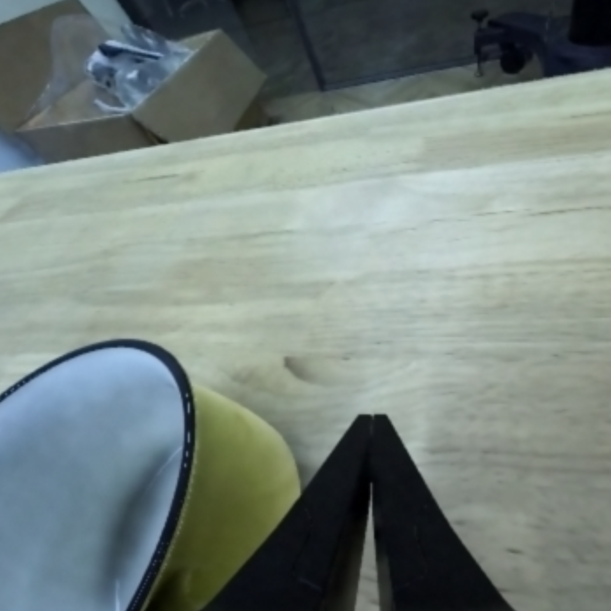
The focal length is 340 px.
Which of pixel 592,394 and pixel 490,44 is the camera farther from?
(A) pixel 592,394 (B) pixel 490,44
(B)
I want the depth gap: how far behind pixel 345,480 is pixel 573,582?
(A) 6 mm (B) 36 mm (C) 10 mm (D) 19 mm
(B)
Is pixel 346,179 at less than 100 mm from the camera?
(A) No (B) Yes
(A)
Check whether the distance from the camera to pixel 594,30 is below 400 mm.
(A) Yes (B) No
(B)
